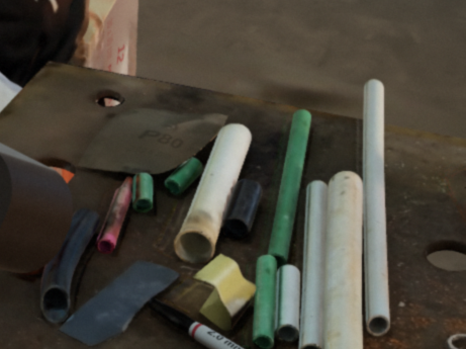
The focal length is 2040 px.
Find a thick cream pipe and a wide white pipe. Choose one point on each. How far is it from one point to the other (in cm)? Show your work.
Thick cream pipe: pixel (340, 211), depth ≈ 190.0 cm
Wide white pipe: pixel (206, 221), depth ≈ 187.8 cm
Offset across the image ≈ 12.5 cm
Depth offset = 190.0 − 187.8 = 2.2 cm
Straight-line distance = √(offset across the image² + depth offset²) = √(12.5² + 2.2²) = 12.7 cm
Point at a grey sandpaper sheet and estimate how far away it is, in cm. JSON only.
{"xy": [151, 134], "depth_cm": 203.1}
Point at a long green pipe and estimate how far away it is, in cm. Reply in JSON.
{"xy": [281, 235], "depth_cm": 188.8}
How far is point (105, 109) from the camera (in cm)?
210.9
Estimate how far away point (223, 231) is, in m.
1.91
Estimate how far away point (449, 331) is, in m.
1.80
